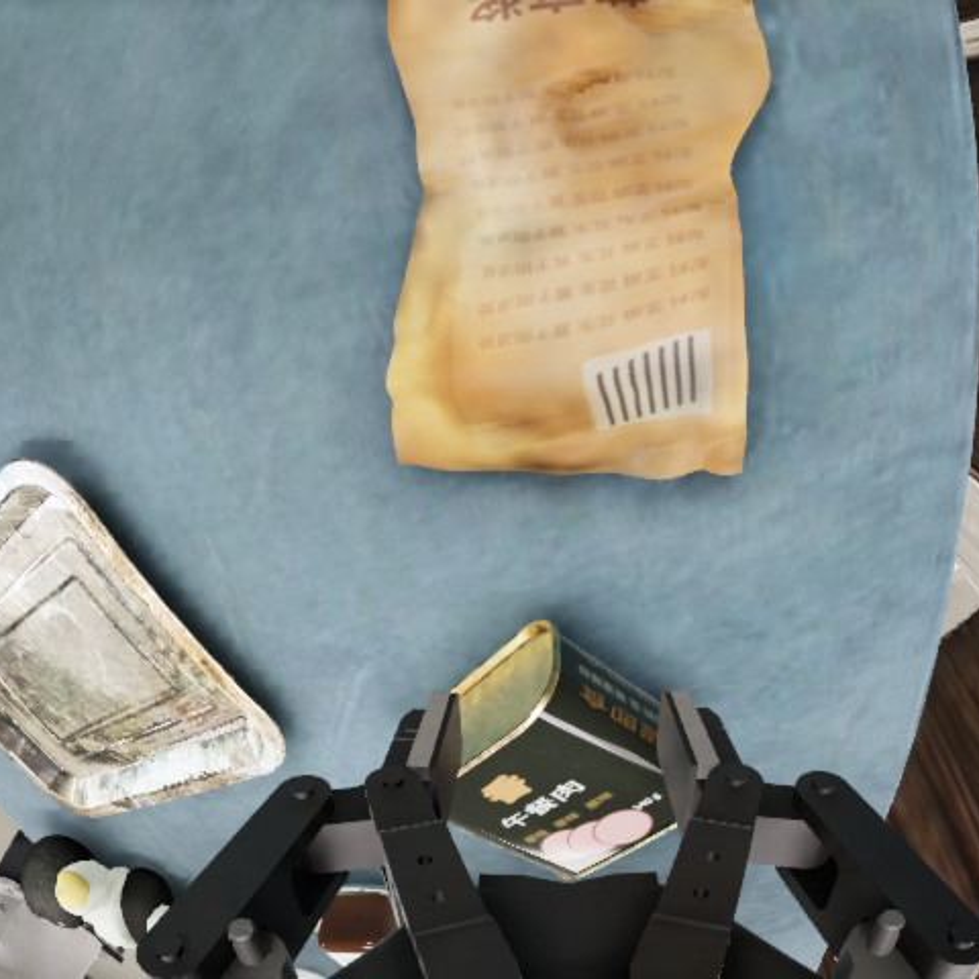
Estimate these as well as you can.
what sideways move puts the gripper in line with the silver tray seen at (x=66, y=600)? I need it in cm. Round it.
left 24 cm
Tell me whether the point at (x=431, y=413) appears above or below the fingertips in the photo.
above
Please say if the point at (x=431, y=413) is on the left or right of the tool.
left
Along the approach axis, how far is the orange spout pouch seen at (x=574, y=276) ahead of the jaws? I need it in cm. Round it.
3 cm
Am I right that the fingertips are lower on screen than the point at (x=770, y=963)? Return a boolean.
false
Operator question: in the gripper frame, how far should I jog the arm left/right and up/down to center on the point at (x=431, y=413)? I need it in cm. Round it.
left 4 cm, up 8 cm
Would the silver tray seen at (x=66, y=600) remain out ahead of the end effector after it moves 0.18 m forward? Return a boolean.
false
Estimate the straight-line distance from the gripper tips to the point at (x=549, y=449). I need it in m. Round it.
0.09 m
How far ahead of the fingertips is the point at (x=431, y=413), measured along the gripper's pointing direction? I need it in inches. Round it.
2 in
